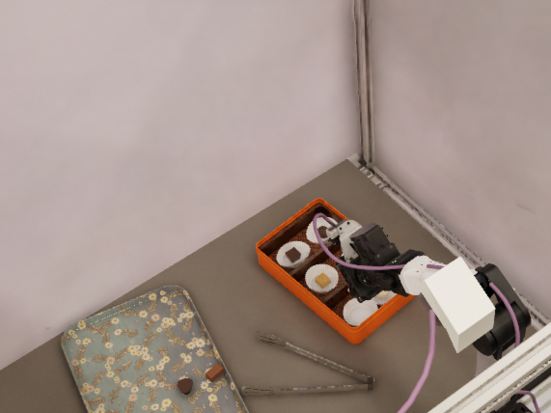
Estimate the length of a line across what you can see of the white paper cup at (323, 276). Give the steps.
True size ≈ 7.0 cm
Edges: (307, 285), (336, 270)
Size in pixels = √((336 - 307)² + (285 - 270)²) = 33 px
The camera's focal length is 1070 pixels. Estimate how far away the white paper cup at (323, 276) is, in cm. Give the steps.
Depth = focal length × true size / size in pixels = 1070 × 7.0 / 33 = 227.0 cm
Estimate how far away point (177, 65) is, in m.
2.037
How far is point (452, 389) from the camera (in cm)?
217.0
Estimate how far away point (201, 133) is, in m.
2.202
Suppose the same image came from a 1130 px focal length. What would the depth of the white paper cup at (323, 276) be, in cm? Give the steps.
Depth = focal length × true size / size in pixels = 1130 × 7.0 / 33 = 239.7 cm
